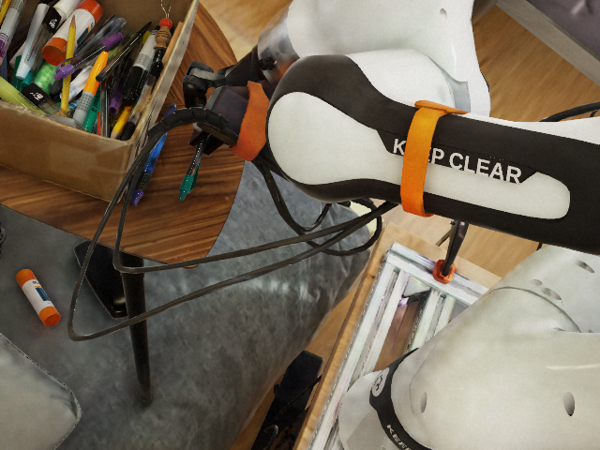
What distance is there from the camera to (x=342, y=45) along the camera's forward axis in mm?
563

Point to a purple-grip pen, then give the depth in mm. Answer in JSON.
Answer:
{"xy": [114, 37], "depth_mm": 828}

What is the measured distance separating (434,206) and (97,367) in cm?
84.2

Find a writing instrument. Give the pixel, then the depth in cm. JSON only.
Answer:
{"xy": [185, 190], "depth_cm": 76.1}

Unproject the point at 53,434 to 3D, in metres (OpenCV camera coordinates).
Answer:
(-0.319, 0.271, 0.971)

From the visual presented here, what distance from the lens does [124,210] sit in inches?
22.65

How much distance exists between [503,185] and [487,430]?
224 millimetres

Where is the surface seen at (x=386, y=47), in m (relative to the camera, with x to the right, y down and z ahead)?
(0.064, -0.131, 0.554)

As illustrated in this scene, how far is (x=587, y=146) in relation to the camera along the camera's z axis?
15.48 inches

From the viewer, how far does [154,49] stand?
2.698 ft

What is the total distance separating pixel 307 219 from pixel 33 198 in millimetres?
713

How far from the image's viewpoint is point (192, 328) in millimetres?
1236

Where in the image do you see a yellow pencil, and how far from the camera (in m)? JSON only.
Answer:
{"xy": [69, 55], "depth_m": 0.776}

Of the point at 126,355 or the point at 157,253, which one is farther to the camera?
the point at 126,355

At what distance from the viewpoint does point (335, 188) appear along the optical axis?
19.34 inches

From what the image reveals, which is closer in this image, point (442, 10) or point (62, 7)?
point (442, 10)

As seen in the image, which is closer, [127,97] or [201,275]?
[127,97]

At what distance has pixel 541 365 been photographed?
55.3 centimetres

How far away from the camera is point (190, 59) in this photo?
89.6 centimetres
